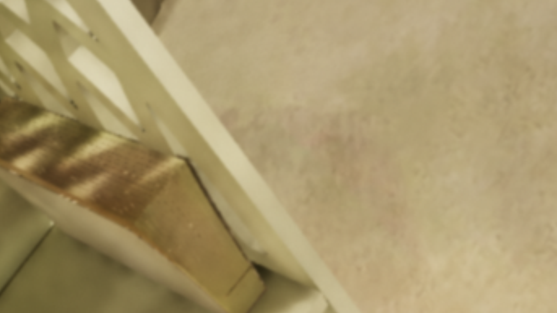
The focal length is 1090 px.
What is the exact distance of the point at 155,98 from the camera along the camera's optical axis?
511 mm

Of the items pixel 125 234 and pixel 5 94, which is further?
pixel 5 94

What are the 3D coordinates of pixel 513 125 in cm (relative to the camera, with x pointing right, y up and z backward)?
(36.1, 4.7, -168.4)

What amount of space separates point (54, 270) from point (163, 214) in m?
0.19

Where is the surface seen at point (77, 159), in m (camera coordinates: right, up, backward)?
(-0.111, -0.002, -0.601)

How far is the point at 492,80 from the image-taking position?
176.5cm

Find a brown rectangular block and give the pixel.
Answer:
[90,188]

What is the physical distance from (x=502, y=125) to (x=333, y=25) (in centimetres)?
46.4

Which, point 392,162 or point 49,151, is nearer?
point 49,151

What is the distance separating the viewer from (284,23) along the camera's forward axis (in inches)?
83.00

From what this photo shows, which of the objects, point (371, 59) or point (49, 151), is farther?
point (371, 59)

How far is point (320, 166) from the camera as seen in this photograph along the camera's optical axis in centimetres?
181.5

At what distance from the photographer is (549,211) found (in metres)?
1.55

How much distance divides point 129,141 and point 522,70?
125.8 centimetres

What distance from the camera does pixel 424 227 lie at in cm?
163.4

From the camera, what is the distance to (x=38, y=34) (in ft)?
1.77

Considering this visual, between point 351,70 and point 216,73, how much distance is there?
301mm

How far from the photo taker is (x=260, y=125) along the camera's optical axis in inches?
76.70
